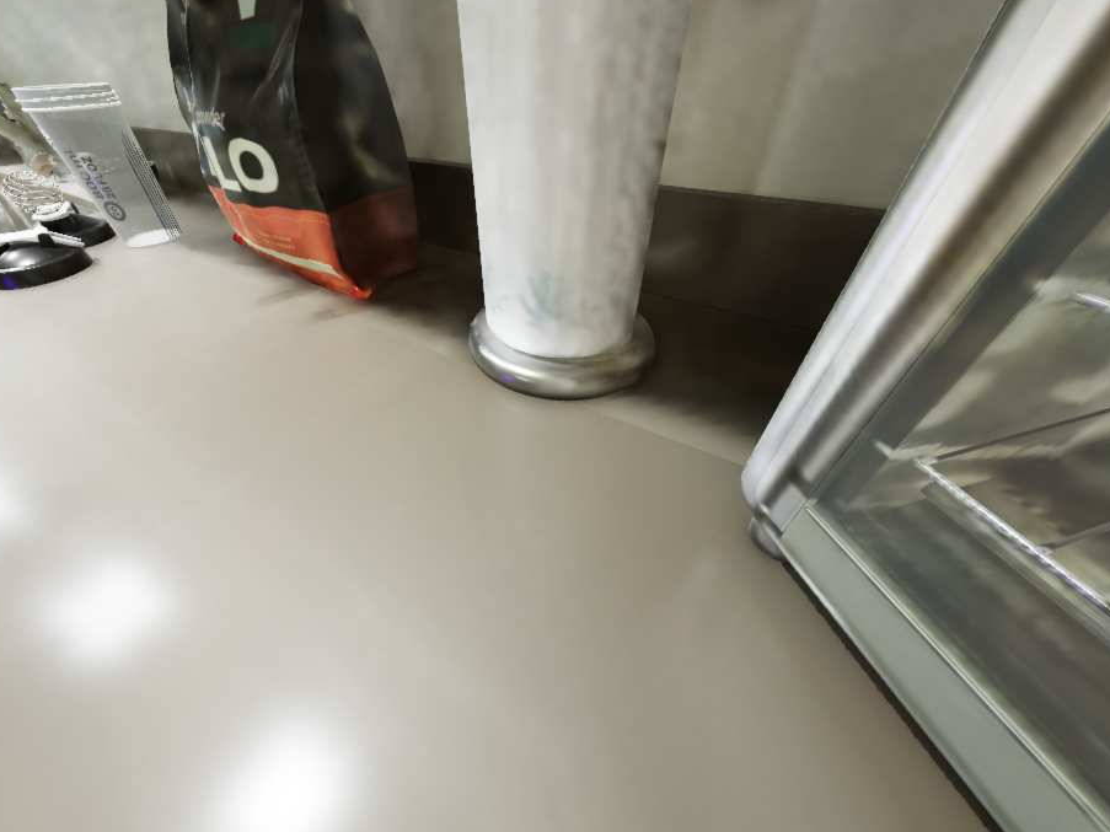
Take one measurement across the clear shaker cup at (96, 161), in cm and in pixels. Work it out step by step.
Real span ≈ 8.9 cm
Opposite edges: (75, 177), (133, 134)
Apparent span = √((133 − 75)² + (177 − 134)²) = 72 px
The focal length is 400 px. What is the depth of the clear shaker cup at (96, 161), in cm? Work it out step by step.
Distance from the camera = focal length × real span / apparent span = 400 × 8.9 / 72 = 49.4 cm
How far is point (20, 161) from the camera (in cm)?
111.1
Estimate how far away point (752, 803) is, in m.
0.137
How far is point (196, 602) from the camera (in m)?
0.192
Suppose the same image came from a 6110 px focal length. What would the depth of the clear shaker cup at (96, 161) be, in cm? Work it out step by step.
Distance from the camera = focal length × real span / apparent span = 6110 × 8.9 / 72 = 755.3 cm
